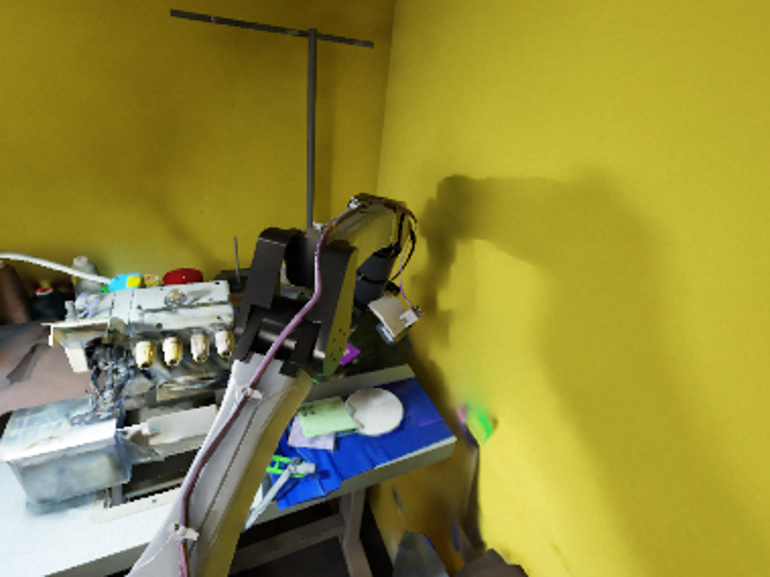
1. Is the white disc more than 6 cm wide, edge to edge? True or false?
true
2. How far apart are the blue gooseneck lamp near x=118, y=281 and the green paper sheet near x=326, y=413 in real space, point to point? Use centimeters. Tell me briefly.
Straight line: 35 cm.
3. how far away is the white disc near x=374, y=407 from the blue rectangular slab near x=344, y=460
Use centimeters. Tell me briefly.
11 cm
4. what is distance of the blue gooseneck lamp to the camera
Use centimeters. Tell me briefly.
About 56 cm.
